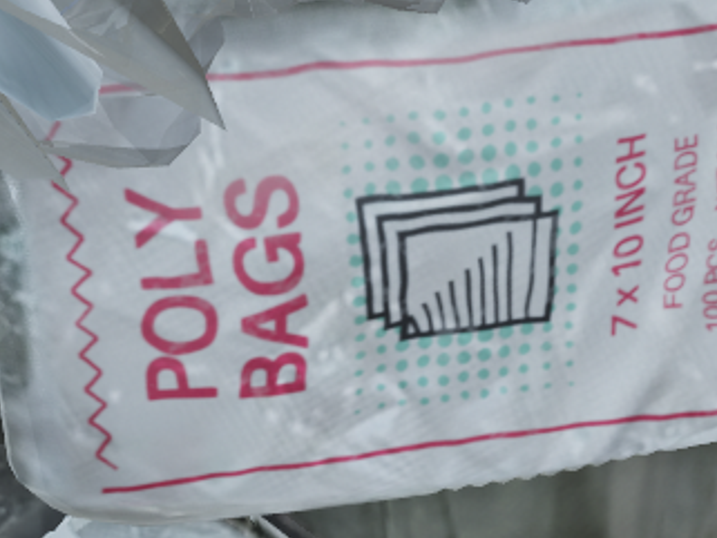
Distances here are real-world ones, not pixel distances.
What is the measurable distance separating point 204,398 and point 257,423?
0.064 feet

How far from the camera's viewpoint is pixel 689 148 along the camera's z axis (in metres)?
0.460

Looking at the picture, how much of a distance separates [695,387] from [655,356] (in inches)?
0.73

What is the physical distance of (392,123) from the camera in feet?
1.432

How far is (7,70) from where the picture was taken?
260mm

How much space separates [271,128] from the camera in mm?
432

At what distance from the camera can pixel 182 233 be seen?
438mm

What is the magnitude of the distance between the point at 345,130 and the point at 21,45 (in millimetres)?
177

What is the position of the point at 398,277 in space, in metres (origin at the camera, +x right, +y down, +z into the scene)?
(0.012, 0.003, 0.455)

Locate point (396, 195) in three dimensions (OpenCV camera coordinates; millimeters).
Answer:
(11, -21, 444)

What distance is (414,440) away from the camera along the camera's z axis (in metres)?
0.486

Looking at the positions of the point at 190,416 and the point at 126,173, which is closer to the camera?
the point at 126,173

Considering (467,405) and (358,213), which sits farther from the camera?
(467,405)

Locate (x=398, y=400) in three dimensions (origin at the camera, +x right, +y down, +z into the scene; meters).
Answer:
(0.012, 0.040, 0.478)

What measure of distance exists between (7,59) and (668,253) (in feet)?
0.873

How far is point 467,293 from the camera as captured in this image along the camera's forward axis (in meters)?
0.464

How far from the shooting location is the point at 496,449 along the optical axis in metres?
0.494

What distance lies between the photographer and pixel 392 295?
45.8cm

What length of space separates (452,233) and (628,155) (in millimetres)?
56

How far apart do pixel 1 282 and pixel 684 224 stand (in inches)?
8.10

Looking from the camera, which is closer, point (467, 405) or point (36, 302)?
point (36, 302)
